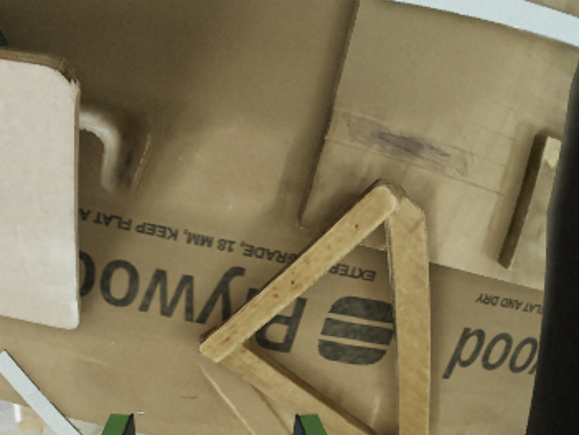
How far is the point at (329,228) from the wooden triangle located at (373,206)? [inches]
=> 1.6 inches.
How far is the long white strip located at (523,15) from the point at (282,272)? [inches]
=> 12.6 inches.
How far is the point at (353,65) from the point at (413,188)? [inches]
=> 4.7 inches.
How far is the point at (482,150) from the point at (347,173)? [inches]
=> 5.2 inches.
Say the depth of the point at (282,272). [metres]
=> 0.401 metres.
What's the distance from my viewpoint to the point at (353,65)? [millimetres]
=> 385 millimetres.
